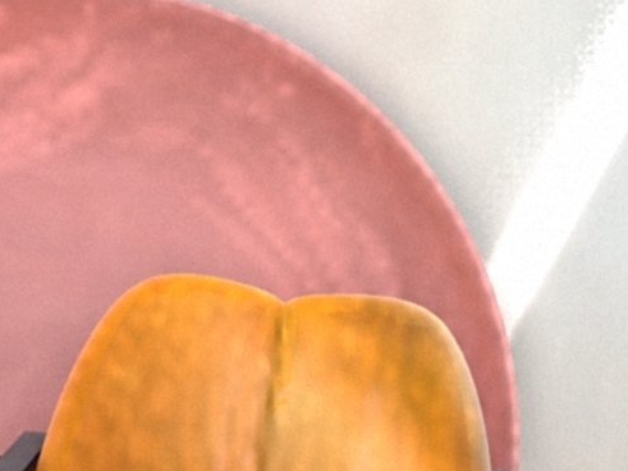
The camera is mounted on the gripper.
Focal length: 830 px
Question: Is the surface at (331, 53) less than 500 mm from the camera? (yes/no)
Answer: Yes.

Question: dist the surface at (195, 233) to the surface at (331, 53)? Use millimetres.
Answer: ~57 mm.

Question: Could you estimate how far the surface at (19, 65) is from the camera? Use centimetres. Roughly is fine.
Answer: ~19 cm.

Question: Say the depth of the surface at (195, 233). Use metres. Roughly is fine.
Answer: ~0.20 m.

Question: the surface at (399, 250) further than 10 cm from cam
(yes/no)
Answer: Yes.

